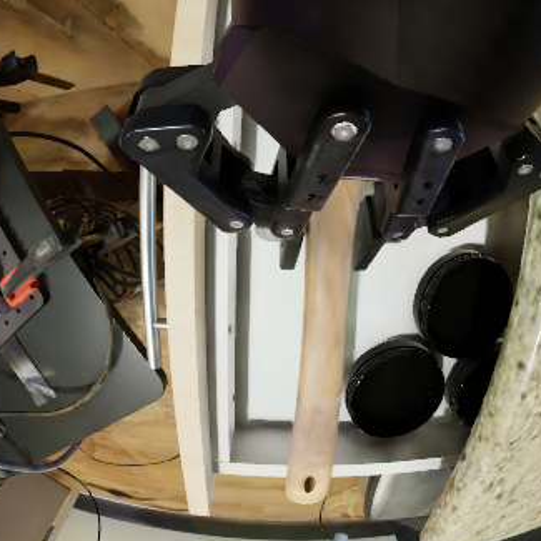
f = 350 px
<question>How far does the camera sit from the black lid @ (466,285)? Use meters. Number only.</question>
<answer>0.280</answer>
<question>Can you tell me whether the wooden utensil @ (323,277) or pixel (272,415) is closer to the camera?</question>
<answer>wooden utensil @ (323,277)</answer>
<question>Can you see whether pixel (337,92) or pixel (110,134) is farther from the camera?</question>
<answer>pixel (110,134)</answer>
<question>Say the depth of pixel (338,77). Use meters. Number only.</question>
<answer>0.064</answer>
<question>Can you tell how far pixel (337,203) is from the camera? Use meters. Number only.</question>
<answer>0.139</answer>
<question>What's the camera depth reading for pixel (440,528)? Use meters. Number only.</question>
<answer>0.212</answer>
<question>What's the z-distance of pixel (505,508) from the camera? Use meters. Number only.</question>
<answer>0.199</answer>
